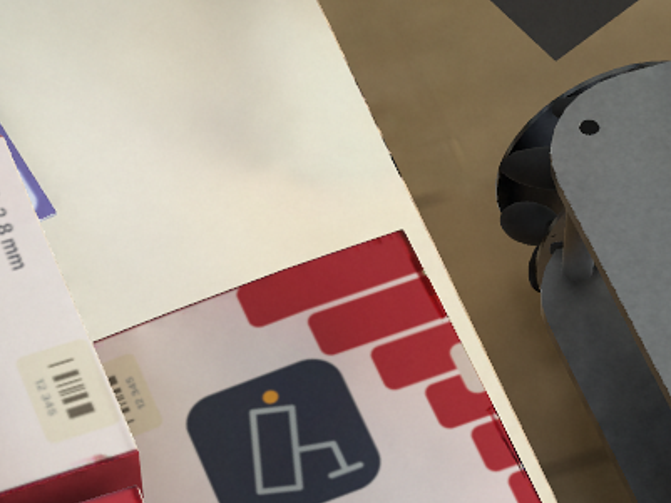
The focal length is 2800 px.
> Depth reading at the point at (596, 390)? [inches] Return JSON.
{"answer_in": 68.0}
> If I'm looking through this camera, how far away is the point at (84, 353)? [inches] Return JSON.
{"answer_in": 24.5}
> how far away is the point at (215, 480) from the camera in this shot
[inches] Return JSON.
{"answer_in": 27.6}
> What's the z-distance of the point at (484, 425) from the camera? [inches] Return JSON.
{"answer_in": 27.8}
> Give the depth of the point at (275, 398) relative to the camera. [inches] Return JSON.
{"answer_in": 28.2}
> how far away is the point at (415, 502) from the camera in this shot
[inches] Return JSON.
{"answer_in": 27.3}
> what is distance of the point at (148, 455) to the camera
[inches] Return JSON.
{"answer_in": 27.9}
